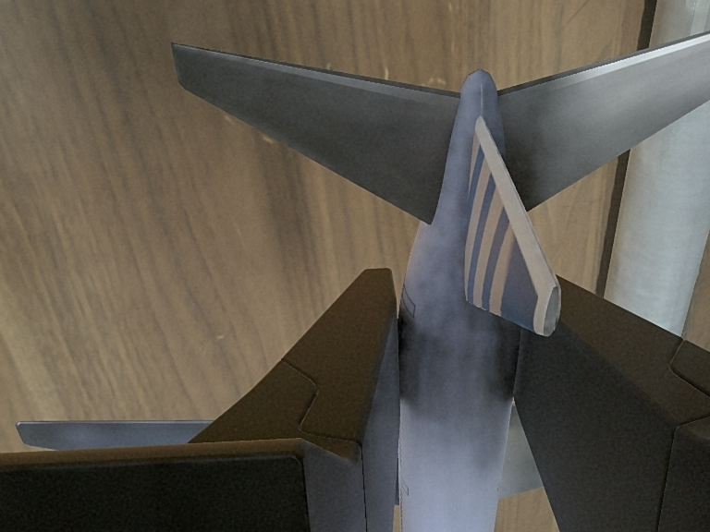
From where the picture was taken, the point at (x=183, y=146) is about 28.0 centimeters away.
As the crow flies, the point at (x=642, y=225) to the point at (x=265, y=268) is 18.7 centimeters.
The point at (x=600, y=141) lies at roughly 7.5 centimeters from the camera.
